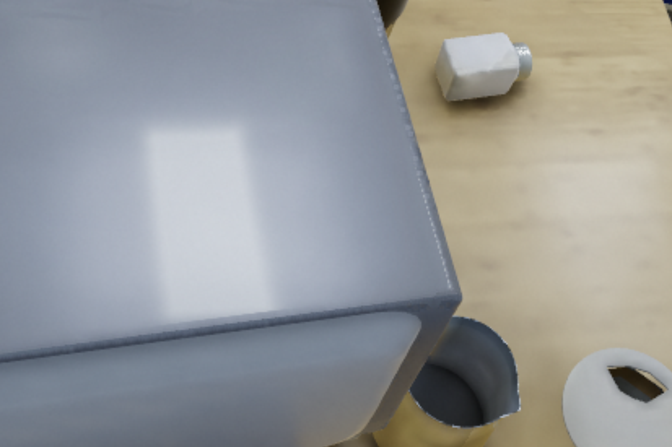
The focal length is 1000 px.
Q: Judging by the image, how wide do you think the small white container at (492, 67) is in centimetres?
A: 6.4cm
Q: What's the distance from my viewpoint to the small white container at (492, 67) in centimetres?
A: 75.1cm
